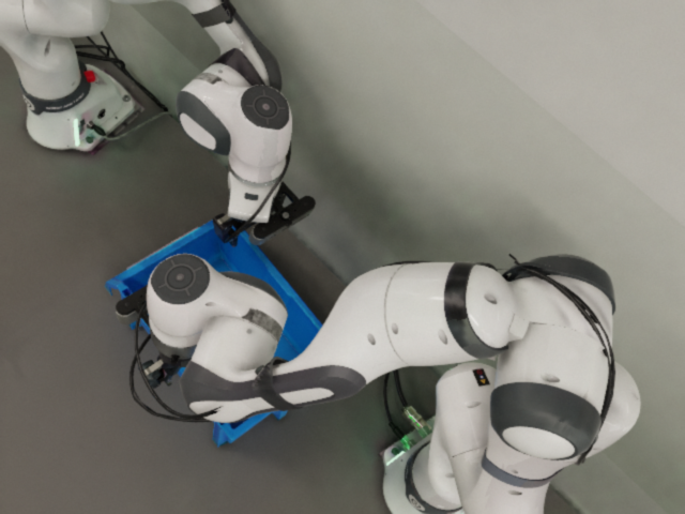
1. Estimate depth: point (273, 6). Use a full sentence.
As far as I can tell, point (273, 6) is 110 cm from the camera.
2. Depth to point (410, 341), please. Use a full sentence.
Seen from the camera, point (410, 341) lies at a depth of 72 cm.
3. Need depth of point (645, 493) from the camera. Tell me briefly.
Looking through the camera, point (645, 493) is about 118 cm away.
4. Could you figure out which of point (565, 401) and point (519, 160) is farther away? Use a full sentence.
Given point (565, 401) and point (519, 160), the farther one from the lens is point (519, 160).
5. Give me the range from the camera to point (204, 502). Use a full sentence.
From the viewpoint of this photo, point (204, 502) is 124 cm away.
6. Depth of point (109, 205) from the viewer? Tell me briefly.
In camera coordinates, point (109, 205) has a depth of 146 cm.
